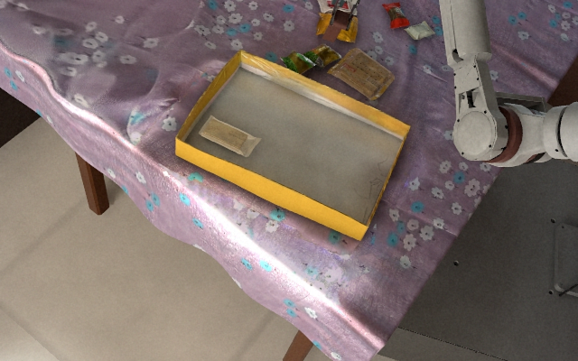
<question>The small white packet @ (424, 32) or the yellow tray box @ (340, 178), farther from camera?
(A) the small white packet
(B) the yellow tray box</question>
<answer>(A) the small white packet</answer>
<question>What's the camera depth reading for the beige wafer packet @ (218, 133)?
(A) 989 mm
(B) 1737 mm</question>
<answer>(A) 989 mm</answer>
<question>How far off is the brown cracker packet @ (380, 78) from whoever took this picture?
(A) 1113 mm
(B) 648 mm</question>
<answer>(A) 1113 mm</answer>
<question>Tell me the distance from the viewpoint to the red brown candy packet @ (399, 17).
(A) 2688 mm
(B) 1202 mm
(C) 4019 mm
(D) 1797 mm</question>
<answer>(B) 1202 mm</answer>
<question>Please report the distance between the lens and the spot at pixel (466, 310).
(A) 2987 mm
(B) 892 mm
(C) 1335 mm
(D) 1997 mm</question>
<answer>(C) 1335 mm</answer>
